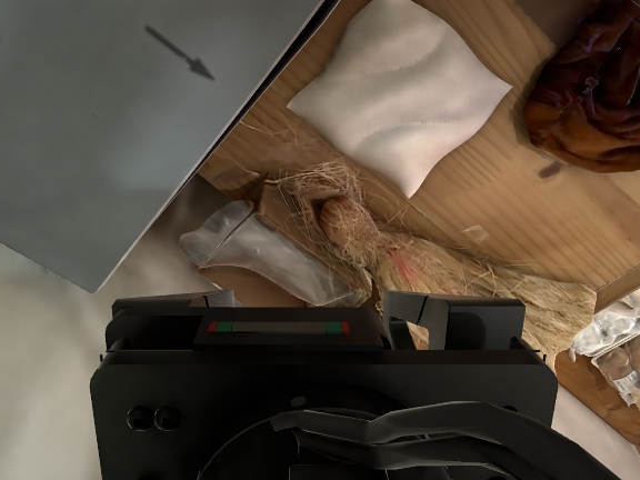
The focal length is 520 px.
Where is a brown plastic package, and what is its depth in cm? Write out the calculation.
Position in the image: (622, 366)
Edge pixels: (607, 351), (635, 393)
Apparent span = √((635 − 607)² + (393 − 351)²) = 50 px
Real span ≈ 8.8 cm
Distance = focal length × real span / apparent span = 520 × 8.8 / 50 = 91.5 cm
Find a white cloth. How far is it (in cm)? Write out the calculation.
Position in the image: (390, 50)
Edge pixels: (350, 159), (450, 27)
Apparent span = √((450 − 350)² + (159 − 27)²) = 166 px
Real span ≈ 13.5 cm
Distance = focal length × real span / apparent span = 520 × 13.5 / 166 = 42.3 cm
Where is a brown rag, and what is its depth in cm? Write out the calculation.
Position in the image: (635, 119)
Edge pixels: (621, 4), (621, 172)
Apparent span = 172 − 4 = 168 px
Real span ≈ 13.2 cm
Distance = focal length × real span / apparent span = 520 × 13.2 / 168 = 40.9 cm
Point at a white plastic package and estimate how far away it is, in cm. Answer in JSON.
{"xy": [620, 310], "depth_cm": 79.9}
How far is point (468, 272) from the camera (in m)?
0.50
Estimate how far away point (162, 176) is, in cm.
27.8
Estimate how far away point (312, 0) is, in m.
0.22
